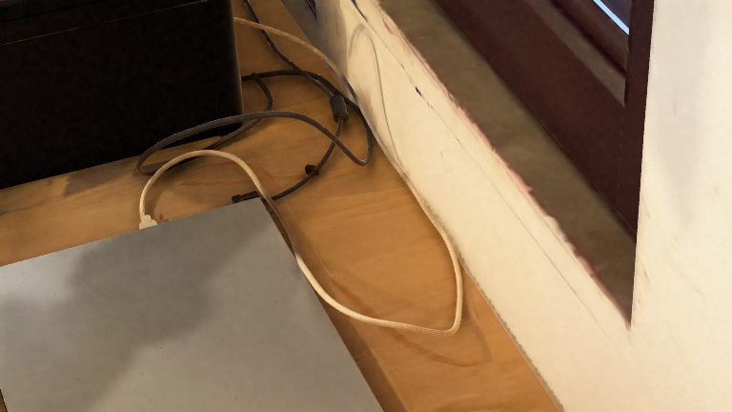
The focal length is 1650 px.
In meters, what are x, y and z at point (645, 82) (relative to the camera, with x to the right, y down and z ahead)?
(0.173, -0.076, 1.023)

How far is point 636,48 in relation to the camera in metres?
1.02

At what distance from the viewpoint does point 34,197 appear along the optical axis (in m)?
1.40

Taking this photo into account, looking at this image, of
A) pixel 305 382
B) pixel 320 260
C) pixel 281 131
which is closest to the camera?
pixel 305 382

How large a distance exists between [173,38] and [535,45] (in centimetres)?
35.0

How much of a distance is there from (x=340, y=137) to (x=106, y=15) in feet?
0.77

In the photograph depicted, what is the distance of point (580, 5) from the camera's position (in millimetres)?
1087

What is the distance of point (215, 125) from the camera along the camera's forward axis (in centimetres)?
129.1

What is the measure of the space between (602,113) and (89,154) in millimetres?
511

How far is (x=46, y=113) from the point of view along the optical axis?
137.9 cm

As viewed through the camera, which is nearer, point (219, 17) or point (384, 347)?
point (384, 347)

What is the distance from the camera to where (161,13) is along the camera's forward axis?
136.2cm

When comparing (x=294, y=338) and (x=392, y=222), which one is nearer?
(x=294, y=338)

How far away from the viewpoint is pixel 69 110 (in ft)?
4.54

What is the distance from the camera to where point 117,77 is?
138.3 cm

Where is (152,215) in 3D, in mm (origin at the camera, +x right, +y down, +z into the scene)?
(-176, 7, 1371)

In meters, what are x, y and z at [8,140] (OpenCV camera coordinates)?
(-0.299, -0.054, 1.381)

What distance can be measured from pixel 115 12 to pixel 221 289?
256 millimetres

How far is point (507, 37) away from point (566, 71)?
0.318 feet

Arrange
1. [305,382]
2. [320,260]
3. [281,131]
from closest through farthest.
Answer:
[305,382] < [320,260] < [281,131]

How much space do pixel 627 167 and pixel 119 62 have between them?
0.49 meters

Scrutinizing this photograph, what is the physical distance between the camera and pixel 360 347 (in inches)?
48.52

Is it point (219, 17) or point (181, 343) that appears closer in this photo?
point (181, 343)
